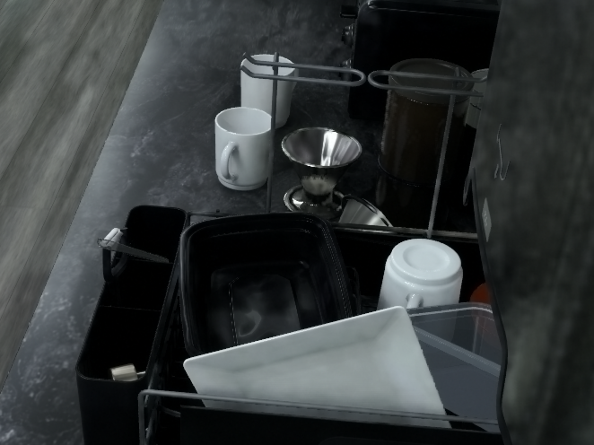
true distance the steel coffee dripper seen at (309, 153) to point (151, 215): 0.37 meters.
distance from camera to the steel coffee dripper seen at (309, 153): 1.36 meters.
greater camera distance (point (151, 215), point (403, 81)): Point (403, 81).
